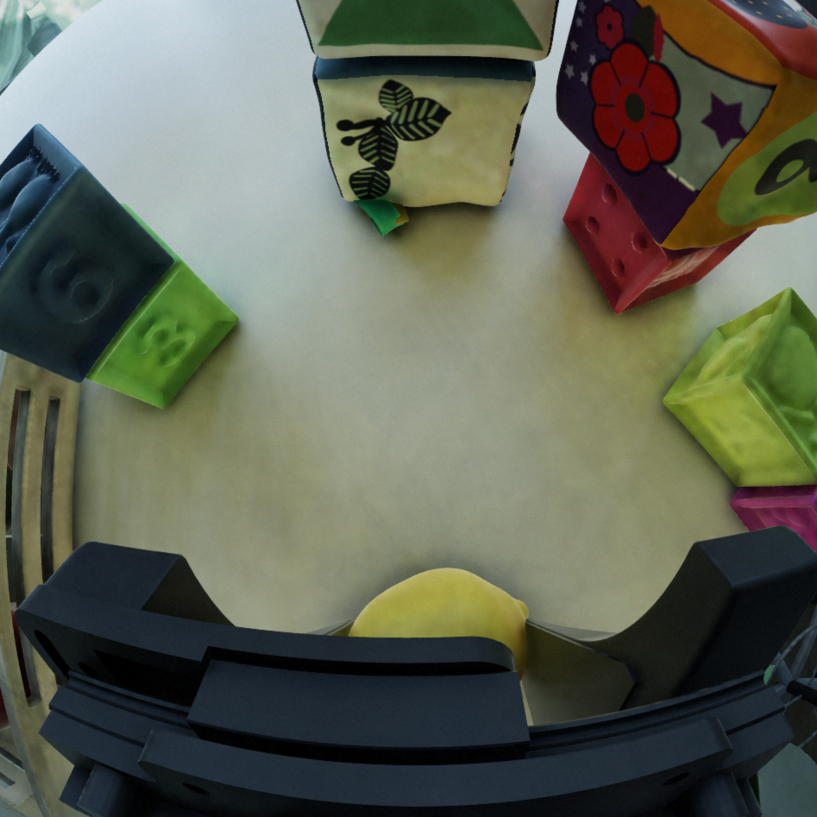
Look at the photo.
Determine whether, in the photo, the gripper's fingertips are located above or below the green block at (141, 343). The gripper's fingertips appear below the green block at (141, 343) in the photo.
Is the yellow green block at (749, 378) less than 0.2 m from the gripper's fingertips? yes
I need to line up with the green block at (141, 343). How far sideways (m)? 0.108 m to the left or so.
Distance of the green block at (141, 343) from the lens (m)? About 0.138 m.
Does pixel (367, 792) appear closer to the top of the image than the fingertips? No.
